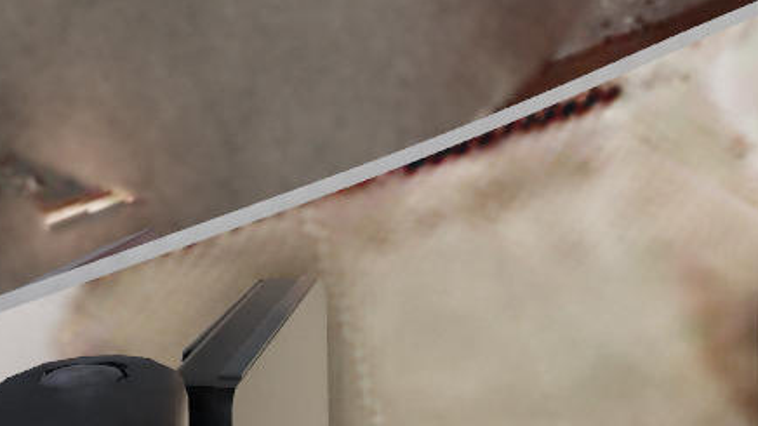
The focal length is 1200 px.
Q: Can you confirm the jaws are lined up with the spot at <739, 383> to within 1 cm? (Y/N)
A: N
Q: Gripper aimed at the spot at <216, 310>, within 1.9 cm? (Y/N)
A: N
Q: How far left or right should I steer the arm to line up with the spot at <242, 233>? (in centimetres)
A: left: 3.1
Q: Give the depth of the spot at <216, 310> relative to the camera. (in centimetres)
A: 12.6
Q: In the approach direction, what's the distance between the fingertips and the spot at <242, 233>? (in centimetres)
A: 0.6
Q: From the tips of the fingers, how far forward along the approach axis is the spot at <739, 383>? (in centimetres)
A: 0.6
